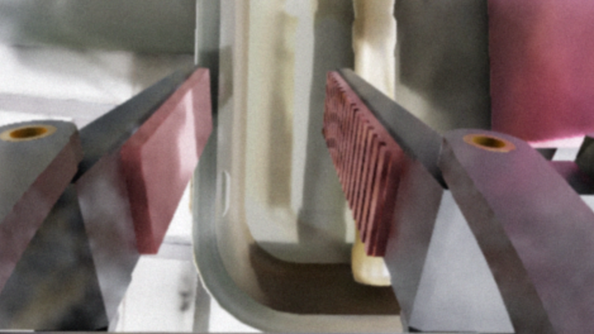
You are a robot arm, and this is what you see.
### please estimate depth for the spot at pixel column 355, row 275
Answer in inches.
7.0 inches

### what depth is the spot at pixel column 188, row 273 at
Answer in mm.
791 millimeters

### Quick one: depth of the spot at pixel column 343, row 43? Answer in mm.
212 millimeters

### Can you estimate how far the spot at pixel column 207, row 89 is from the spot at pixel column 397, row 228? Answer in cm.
7.8 centimeters

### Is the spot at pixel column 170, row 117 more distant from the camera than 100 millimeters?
no

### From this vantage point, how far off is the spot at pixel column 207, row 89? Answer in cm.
11.5 centimeters

